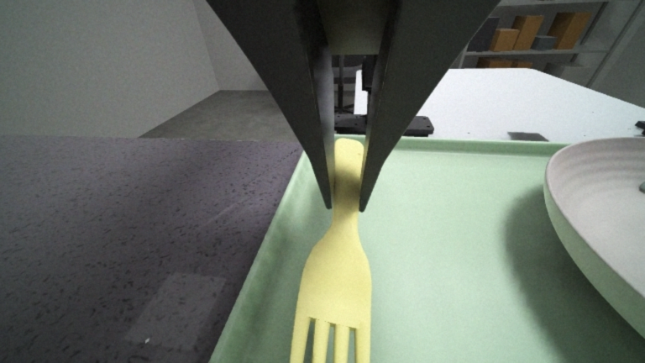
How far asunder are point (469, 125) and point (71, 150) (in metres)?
0.656

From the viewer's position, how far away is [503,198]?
16.4 centimetres

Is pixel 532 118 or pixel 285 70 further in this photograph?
pixel 532 118

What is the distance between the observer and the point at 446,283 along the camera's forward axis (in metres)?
0.116

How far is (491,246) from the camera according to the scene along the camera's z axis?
132 millimetres

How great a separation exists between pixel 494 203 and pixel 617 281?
81 millimetres

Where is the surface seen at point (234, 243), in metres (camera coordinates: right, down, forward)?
(-0.057, 0.040, 0.145)

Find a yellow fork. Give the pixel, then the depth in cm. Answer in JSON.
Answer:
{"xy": [328, 286], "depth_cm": 8.1}

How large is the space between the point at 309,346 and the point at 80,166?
0.286m

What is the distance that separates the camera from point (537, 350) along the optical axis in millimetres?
92

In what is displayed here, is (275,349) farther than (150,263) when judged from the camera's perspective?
No

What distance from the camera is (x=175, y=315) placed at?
11.1 cm

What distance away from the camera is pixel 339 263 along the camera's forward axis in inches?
3.37

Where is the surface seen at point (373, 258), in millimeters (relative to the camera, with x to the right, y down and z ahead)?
(29, 44, 129)

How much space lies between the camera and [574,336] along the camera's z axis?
0.314 ft

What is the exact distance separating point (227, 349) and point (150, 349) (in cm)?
4.2

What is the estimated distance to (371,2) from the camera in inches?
2.89
